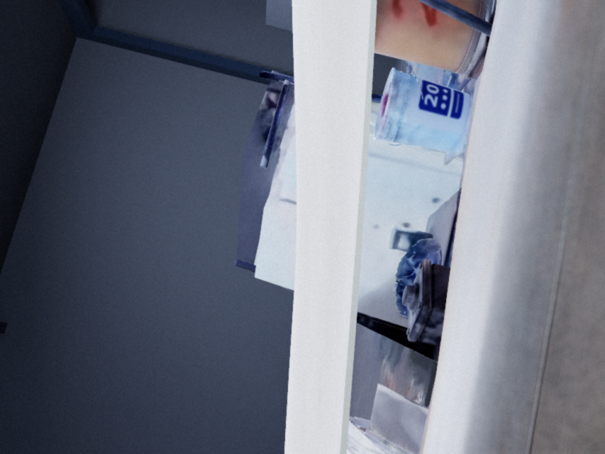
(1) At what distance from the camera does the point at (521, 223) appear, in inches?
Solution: 18.3 in.
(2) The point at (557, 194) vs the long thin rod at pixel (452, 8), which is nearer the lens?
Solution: The point at (557, 194).
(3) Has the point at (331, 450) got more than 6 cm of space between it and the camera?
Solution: Yes.
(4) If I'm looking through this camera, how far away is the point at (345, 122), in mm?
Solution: 127 mm.
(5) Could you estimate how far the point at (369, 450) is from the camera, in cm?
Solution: 165.6 cm.
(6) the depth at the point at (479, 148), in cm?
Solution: 68.2 cm.
